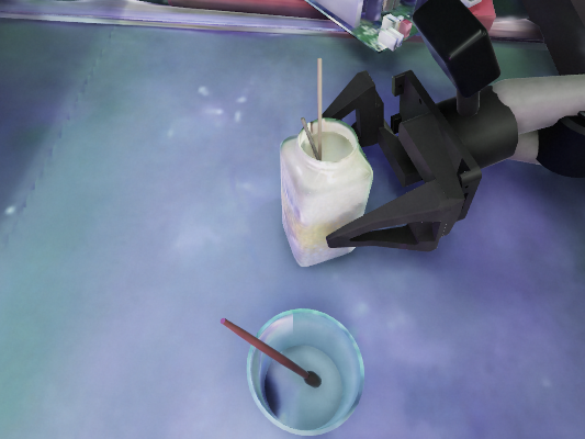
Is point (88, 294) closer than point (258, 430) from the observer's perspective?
No

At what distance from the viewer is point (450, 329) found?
294 millimetres

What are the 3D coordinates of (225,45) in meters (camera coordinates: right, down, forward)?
(-0.078, -0.204, 0.467)

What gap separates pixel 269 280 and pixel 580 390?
238 millimetres

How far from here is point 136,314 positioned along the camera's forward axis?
0.300 meters

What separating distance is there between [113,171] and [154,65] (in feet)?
0.491

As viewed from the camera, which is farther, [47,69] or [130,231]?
[47,69]

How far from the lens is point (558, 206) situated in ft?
1.160

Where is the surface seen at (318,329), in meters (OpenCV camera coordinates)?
(0.017, 0.069, 0.245)

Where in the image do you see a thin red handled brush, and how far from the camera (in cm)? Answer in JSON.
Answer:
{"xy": [311, 375], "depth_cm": 25.6}

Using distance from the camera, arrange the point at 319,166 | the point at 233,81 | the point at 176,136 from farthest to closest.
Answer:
the point at 233,81, the point at 176,136, the point at 319,166

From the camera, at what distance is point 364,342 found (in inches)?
11.39

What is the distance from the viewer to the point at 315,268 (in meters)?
0.320

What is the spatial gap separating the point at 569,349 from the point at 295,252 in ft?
0.713

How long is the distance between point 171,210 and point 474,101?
0.825 ft

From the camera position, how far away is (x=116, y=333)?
0.960 feet

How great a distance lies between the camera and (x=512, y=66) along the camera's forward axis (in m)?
0.456

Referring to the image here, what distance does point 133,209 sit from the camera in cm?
34.8
